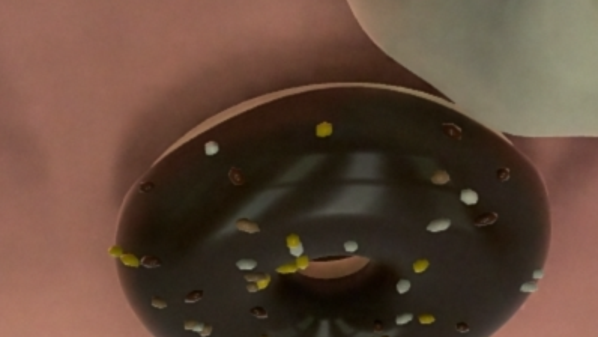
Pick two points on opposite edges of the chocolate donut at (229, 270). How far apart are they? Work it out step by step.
Physical span ≈ 6.3 cm
Opposite edges: (114, 243), (552, 233)
Span in pixels = √((552 − 114)² + (243 − 233)²) = 438 px
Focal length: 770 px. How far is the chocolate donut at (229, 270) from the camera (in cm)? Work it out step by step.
Distance = focal length × physical span / span in pixels = 770 × 6.3 / 438 = 11.1 cm
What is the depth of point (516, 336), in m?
0.162
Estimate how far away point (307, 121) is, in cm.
9.6
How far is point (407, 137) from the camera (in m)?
0.097
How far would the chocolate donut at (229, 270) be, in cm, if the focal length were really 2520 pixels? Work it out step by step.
Distance = focal length × physical span / span in pixels = 2520 × 6.3 / 438 = 36.2 cm
